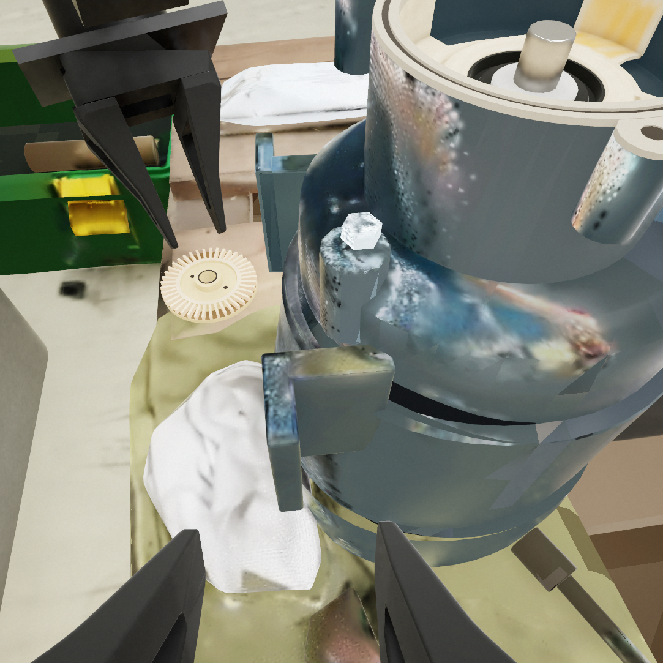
Is the gripper going to be short of the cream impeller even after moving 10 centimeters in the direction it points? True or false?

True

How far should I advance the hand so its fingertips are level with the surface at (282, 347)? Measure in centimetres.

9.1 centimeters

What's the gripper-frame vertical offset between the gripper's line and the surface at (282, 347)? Measure in centimetres.

0.3 centimeters up

is the cream impeller left of the jaws
True or false?

True

Say whether the arm needs to shift left or right to align with the surface at (524, 0).

Right

Q: lateral offset of the surface at (282, 347) from the end effector's fingertips. Measure in centimetres.

0.7 centimeters left

